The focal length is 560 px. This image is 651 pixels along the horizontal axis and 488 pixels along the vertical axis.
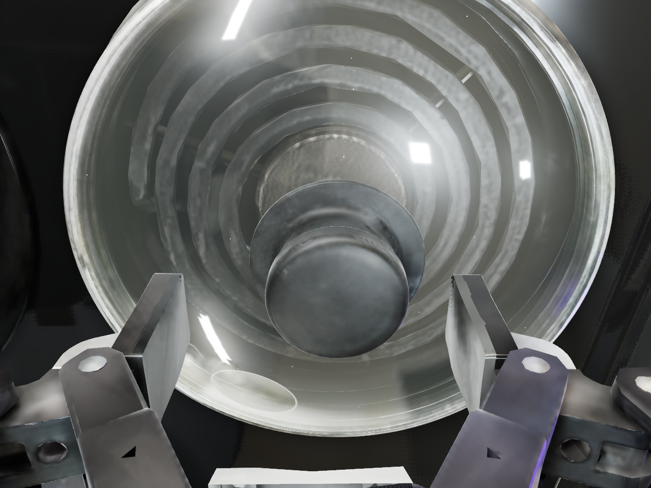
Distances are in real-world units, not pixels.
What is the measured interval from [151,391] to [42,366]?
16.6 cm

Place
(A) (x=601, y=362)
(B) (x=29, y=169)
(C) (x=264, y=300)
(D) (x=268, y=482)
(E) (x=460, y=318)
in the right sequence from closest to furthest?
1. (D) (x=268, y=482)
2. (E) (x=460, y=318)
3. (C) (x=264, y=300)
4. (B) (x=29, y=169)
5. (A) (x=601, y=362)

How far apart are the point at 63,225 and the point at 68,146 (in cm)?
5.1

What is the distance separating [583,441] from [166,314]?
0.301 feet

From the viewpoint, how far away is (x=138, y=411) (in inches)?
3.55

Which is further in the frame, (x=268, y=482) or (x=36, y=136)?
(x=36, y=136)

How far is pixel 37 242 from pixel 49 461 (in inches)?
5.74

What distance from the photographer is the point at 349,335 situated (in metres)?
0.165

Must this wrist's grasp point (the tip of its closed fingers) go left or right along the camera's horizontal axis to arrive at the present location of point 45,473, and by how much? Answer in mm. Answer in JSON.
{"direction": "left", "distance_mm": 50}

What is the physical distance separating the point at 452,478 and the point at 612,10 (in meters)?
0.174

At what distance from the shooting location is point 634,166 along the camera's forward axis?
0.212m

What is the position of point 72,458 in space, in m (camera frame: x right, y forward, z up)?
(-0.048, 0.106, -0.041)

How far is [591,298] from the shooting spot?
0.781ft

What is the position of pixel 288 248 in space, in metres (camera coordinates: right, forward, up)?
(-0.011, 0.159, -0.001)

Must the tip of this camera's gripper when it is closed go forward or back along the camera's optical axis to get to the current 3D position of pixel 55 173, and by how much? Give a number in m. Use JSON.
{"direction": "forward", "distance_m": 0.056}

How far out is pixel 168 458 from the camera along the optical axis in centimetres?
8.1

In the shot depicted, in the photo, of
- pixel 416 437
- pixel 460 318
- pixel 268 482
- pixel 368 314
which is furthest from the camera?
pixel 416 437

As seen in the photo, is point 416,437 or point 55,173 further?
point 416,437

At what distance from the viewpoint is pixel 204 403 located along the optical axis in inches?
9.21

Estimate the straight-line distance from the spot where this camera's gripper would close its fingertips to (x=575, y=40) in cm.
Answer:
12.4

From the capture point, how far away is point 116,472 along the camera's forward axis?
7.9 cm

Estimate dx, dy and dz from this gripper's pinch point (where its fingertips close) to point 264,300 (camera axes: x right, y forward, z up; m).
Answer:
(-0.018, 0.030, -0.006)

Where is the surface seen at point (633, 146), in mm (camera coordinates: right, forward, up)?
(114, 208, 36)

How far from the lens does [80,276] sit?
0.236 metres

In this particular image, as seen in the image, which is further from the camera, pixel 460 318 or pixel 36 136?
pixel 36 136

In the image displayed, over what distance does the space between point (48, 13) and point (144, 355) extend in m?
0.137

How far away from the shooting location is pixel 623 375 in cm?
10.3
